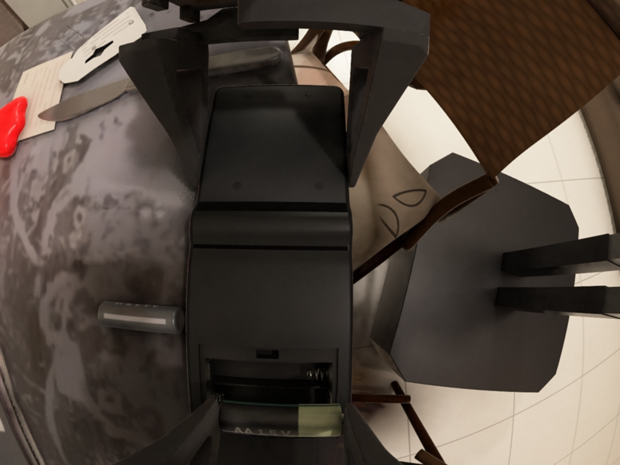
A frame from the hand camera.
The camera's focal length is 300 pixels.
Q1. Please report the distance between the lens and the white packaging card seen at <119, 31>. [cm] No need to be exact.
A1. The camera is 17 centimetres from the white packaging card seen at <119, 31>.

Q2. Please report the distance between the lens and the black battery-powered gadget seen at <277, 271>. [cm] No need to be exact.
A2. The camera is 13 centimetres from the black battery-powered gadget seen at <277, 271>.

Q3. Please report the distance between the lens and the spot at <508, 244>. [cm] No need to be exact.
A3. The camera is 70 centimetres from the spot at <508, 244>.

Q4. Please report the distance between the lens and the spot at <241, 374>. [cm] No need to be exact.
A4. The camera is 13 centimetres from the spot at <241, 374>.

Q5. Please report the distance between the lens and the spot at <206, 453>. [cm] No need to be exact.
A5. The camera is 8 centimetres from the spot at <206, 453>.

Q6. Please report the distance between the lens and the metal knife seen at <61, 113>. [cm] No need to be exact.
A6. The camera is 16 centimetres from the metal knife seen at <61, 113>.

